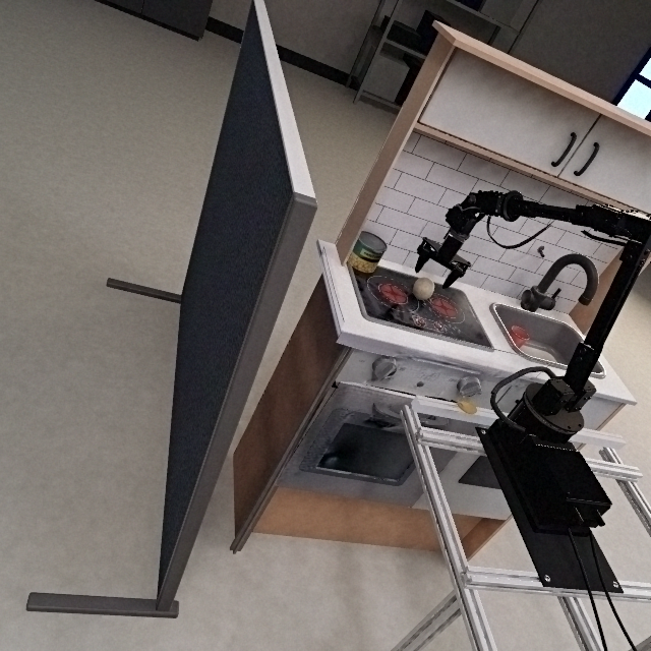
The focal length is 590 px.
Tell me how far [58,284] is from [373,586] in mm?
1243

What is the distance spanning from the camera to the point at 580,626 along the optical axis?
0.77 metres

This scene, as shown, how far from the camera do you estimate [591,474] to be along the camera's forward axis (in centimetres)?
86.3

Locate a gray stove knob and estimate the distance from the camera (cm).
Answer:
(389, 363), 101.1 cm

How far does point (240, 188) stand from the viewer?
1.05 meters

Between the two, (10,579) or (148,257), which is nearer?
(10,579)

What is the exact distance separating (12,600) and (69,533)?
0.533 ft

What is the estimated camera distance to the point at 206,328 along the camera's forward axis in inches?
46.04

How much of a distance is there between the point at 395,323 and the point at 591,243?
53.4 centimetres

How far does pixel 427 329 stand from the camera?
1.06 metres

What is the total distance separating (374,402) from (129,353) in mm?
886

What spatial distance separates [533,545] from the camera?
2.647 feet

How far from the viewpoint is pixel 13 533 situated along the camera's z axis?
1.18 meters

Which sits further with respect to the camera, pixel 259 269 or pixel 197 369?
pixel 197 369

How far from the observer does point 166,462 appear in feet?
4.78

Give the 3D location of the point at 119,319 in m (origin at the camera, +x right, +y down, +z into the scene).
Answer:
(-0.617, -0.017, 1.772)

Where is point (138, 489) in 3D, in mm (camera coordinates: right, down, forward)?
(-432, 380, 1369)

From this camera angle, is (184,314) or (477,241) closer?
(477,241)
